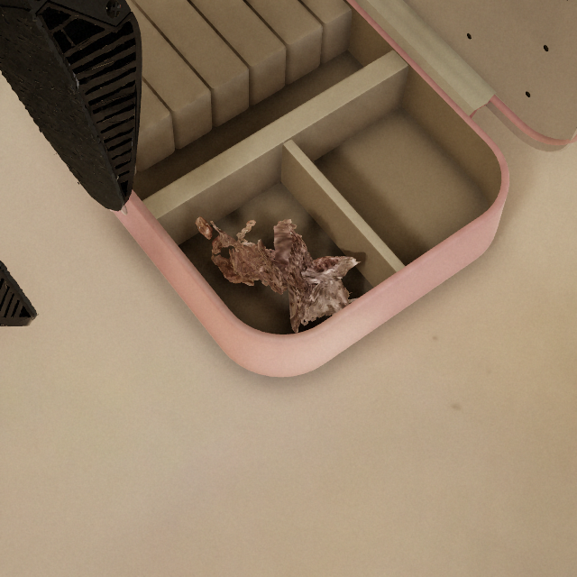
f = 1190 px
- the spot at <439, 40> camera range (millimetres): 398
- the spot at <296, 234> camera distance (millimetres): 371
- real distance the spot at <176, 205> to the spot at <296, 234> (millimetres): 39
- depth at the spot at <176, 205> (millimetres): 375
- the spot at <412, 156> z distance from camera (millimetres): 416
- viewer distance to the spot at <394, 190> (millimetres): 409
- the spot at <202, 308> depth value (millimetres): 372
